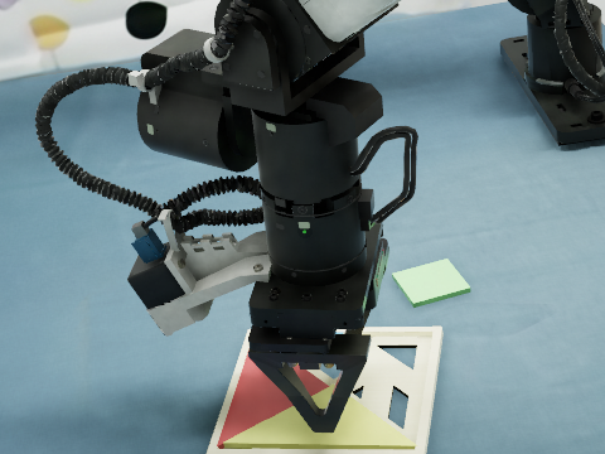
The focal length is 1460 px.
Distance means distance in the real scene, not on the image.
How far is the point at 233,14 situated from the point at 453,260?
0.386 metres

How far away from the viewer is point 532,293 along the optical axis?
100.5 centimetres

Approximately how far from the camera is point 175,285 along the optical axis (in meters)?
0.861

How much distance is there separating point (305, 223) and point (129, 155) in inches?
19.01

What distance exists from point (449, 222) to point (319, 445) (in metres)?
0.277

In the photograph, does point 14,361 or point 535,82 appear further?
point 535,82

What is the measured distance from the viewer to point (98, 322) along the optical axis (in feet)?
3.405

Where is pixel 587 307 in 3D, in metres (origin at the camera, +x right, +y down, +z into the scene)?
(0.193, 0.054, 0.983)

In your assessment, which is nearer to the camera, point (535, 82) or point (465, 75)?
point (535, 82)

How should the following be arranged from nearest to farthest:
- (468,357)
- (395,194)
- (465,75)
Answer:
(468,357) → (395,194) → (465,75)

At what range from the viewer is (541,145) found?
118.7cm

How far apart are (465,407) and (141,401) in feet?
0.693

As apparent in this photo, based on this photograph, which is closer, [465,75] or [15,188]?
[15,188]

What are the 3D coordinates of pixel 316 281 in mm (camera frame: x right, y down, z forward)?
(8, 31, 824)

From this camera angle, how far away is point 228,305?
103.6cm

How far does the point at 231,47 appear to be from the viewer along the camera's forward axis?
73.9 centimetres

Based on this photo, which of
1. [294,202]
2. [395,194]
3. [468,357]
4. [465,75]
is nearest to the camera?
[294,202]

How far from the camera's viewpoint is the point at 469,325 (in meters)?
0.981

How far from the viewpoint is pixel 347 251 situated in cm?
82.1

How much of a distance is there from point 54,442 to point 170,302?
13.4 cm

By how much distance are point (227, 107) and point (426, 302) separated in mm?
267

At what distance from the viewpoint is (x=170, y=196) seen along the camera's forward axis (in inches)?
46.73

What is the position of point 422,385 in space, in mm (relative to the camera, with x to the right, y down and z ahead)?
(76, 101, 925)
